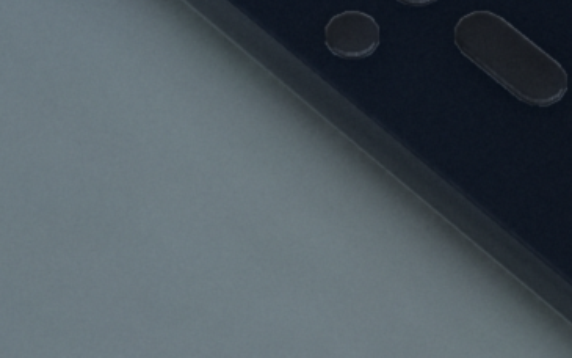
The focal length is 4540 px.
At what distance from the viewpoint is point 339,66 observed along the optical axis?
56.8 centimetres

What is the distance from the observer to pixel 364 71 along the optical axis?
22.32 inches

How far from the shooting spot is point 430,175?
1.841ft

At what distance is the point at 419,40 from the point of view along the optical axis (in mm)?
570

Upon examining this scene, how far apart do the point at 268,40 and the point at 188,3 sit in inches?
0.66

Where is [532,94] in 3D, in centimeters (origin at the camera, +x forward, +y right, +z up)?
(56.3, 3.1, 1.0)

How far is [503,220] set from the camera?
1.820ft

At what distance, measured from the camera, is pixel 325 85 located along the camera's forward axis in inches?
22.37

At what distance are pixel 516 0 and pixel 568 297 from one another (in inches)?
1.66

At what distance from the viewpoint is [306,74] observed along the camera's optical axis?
570 mm

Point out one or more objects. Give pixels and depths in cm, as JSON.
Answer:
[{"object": "black remote control", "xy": [495, 58], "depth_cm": 56.6}]

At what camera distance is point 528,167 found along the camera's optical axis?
0.559 m

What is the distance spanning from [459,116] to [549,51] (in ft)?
0.049

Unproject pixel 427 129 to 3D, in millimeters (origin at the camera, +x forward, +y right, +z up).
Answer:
(562, 17, 6)
